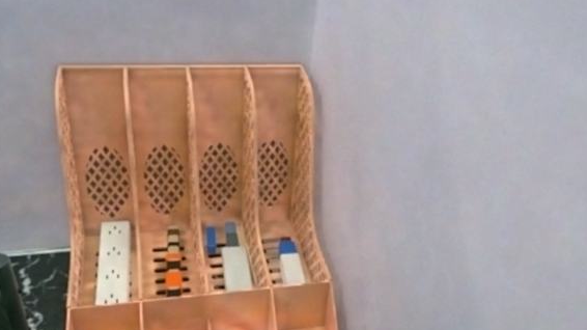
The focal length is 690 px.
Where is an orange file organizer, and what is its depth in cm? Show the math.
Position in the image: (118, 102)
Edges: (70, 230), (312, 205)
Span in pixels = √((312 - 70)² + (230 - 205)²) = 243 px
True span ≈ 34.1 cm
Depth = focal length × true span / span in pixels = 690 × 34.1 / 243 = 96.8 cm
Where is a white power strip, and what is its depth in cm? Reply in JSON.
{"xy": [110, 277], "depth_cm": 95.4}
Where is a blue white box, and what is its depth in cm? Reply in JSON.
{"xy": [285, 251], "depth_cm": 105.2}
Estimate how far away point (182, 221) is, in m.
1.09
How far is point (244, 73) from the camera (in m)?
0.99
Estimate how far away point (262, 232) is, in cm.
112.6
